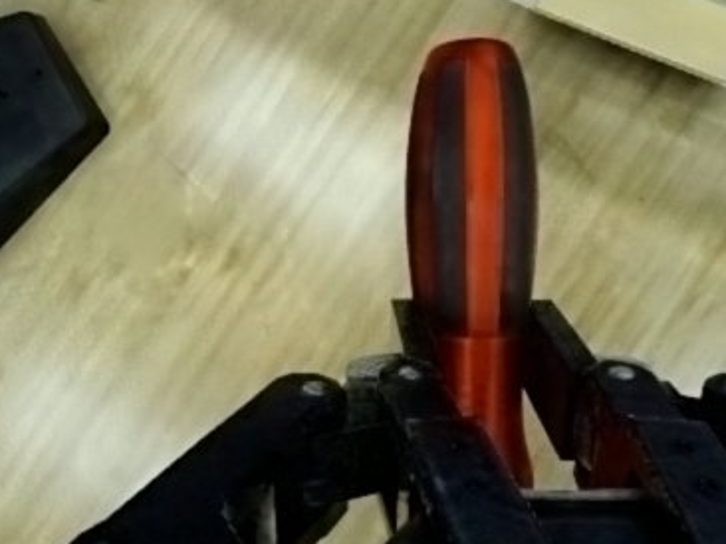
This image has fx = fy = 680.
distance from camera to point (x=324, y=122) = 10 inches.
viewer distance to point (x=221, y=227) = 10 inches.
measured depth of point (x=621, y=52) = 11 inches.
